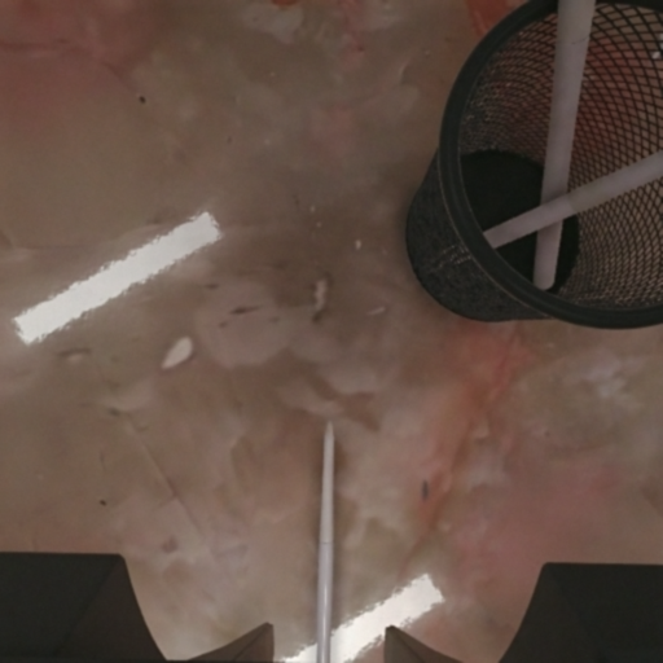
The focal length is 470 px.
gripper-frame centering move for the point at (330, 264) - left by 0.001 meters / up by 0.092 meters
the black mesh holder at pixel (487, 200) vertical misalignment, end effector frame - up by 0.120 meters
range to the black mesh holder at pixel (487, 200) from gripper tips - 0.179 meters
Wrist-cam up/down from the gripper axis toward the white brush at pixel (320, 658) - down
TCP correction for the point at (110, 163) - left by 0.100 meters / up by 0.135 meters
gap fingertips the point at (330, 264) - 0.140 meters
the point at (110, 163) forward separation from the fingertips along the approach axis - 0.120 meters
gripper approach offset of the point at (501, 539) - 0.066 meters
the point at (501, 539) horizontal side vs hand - right
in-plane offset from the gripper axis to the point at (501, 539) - right by 0.075 meters / down by 0.023 meters
